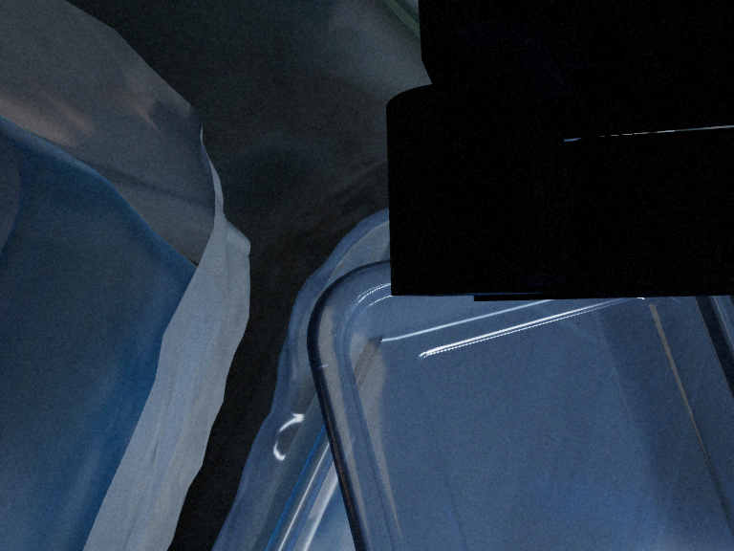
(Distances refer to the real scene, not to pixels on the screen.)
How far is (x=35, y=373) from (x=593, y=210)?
0.233ft

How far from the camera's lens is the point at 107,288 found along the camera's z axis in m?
0.075

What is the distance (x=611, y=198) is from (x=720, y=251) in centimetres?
1.4

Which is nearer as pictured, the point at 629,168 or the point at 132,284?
the point at 629,168

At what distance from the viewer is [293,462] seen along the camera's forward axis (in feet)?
0.450

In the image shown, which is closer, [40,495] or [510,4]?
[510,4]

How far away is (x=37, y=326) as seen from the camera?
0.196 feet

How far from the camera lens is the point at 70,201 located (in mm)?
62

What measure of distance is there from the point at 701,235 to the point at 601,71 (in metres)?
0.024

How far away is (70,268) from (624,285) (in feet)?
0.224

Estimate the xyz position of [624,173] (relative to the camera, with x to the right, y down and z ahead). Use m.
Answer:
(0.031, -0.012, 0.064)

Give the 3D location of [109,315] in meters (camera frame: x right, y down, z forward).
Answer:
(-0.038, 0.006, 0.078)

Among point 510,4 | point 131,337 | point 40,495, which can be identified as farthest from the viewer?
point 131,337

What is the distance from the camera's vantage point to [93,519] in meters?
0.095

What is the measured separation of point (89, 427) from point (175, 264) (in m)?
0.045

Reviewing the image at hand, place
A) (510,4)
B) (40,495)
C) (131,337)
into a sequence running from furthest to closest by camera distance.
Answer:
(131,337) > (40,495) > (510,4)

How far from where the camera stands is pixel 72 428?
7.5cm

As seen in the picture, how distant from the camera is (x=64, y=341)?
6.7 cm

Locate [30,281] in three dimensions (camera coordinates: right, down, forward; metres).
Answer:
(-0.036, 0.001, 0.056)

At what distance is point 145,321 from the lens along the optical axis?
3.91 inches

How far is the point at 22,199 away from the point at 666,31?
7.4 centimetres

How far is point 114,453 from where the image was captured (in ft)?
0.325

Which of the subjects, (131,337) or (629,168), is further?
(131,337)
